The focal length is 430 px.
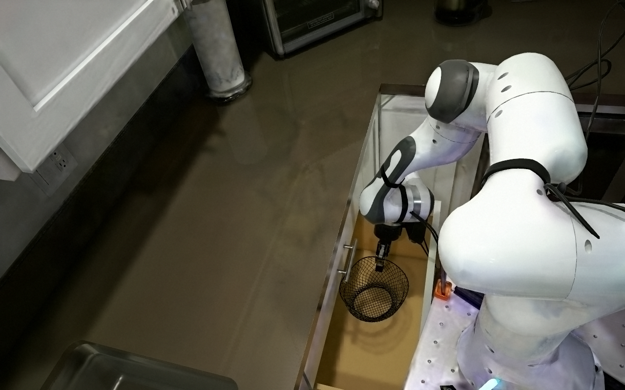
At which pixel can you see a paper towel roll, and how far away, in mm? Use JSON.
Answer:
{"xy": [218, 43], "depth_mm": 1258}

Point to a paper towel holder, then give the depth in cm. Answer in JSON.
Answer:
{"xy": [228, 98], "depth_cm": 136.7}

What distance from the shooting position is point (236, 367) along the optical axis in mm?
805

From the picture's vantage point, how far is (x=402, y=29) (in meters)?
1.533

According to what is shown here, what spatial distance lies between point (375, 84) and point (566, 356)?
0.938m

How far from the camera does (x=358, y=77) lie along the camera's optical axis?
137.3 centimetres

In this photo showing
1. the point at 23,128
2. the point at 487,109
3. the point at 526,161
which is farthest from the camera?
the point at 487,109

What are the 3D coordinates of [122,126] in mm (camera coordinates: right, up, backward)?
(-518, 189, -1168)

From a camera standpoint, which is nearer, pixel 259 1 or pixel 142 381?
pixel 142 381

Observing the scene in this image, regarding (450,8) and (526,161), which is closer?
(526,161)

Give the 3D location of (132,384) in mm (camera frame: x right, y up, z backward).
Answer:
(-435, -459, -1033)

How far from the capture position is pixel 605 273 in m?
0.425

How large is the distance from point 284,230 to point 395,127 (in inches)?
26.13

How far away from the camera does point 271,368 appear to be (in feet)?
2.610

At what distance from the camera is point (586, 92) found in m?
1.186

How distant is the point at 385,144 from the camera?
5.059 ft

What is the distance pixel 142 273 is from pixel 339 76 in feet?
2.781

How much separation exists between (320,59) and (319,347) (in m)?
0.956

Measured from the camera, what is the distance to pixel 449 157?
2.849 ft

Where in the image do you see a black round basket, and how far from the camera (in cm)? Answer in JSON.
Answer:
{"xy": [379, 319], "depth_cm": 111.5}
